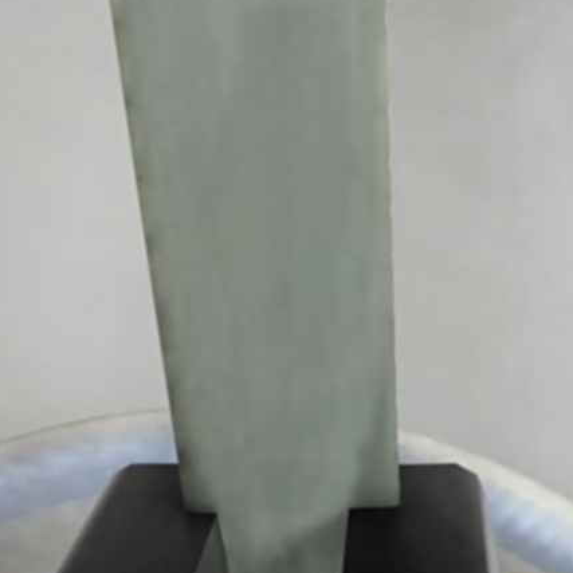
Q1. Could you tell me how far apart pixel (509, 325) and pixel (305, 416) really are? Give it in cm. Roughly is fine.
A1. around 15 cm

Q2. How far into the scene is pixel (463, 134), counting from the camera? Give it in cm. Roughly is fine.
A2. around 22 cm

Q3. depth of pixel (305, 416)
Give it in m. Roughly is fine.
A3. around 0.06 m

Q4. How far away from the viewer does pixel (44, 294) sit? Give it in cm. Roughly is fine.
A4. around 22 cm

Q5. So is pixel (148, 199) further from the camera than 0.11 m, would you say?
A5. nope

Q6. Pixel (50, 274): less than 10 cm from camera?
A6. nope

